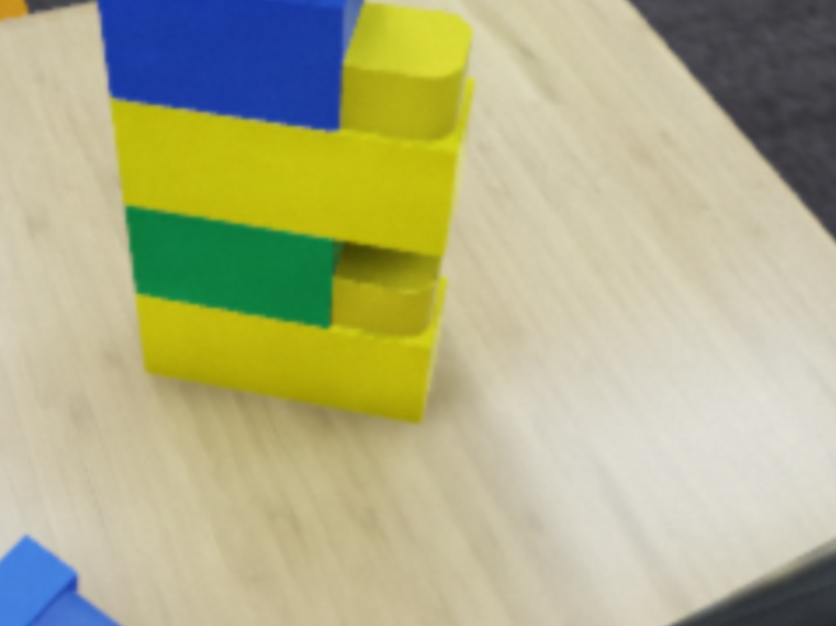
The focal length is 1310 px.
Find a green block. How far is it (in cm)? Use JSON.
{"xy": [176, 250], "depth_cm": 39.3}
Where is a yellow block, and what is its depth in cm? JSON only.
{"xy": [365, 173], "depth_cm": 35.2}
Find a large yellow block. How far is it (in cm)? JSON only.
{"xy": [383, 354], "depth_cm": 40.8}
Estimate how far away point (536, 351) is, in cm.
45.0
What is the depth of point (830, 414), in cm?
43.4
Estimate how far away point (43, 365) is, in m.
0.446
